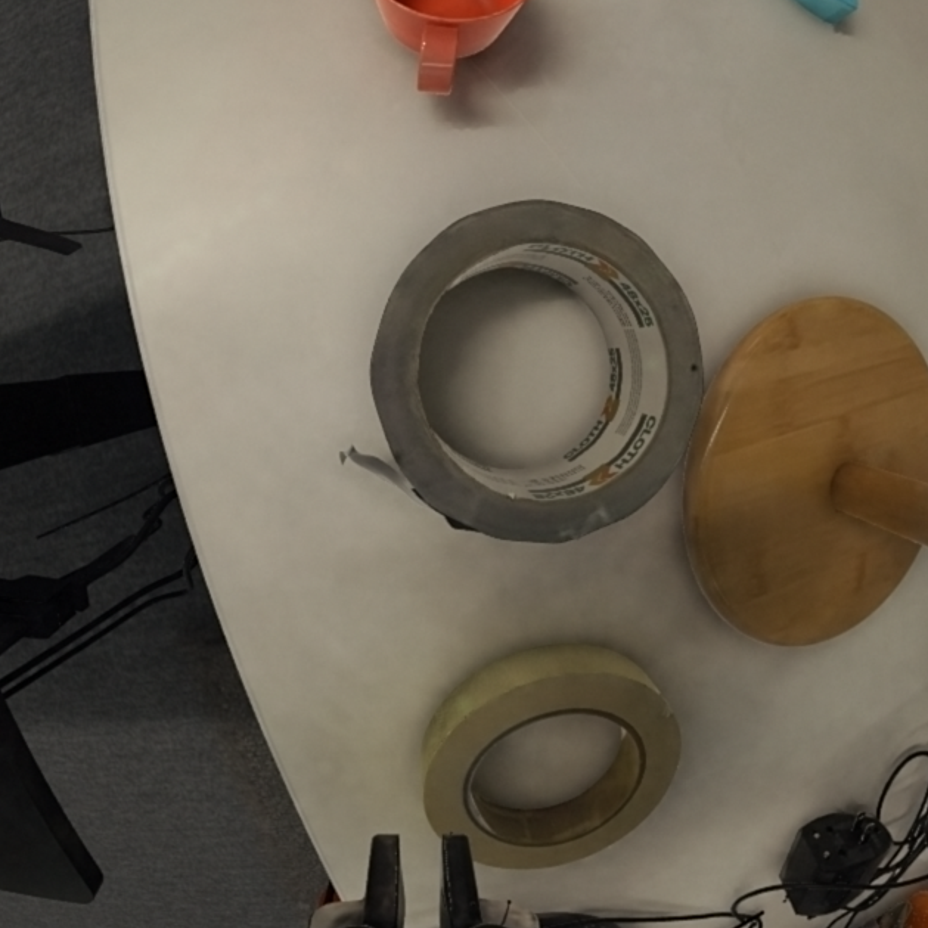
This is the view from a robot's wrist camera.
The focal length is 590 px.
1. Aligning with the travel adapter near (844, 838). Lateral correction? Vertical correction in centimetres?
Right by 27.4 cm, down by 12.6 cm
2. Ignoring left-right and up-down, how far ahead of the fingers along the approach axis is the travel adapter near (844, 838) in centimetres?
11.3 cm
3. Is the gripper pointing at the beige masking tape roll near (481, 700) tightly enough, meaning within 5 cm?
Yes
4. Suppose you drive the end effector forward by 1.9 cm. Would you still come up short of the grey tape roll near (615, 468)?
Yes
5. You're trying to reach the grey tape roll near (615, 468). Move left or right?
Right
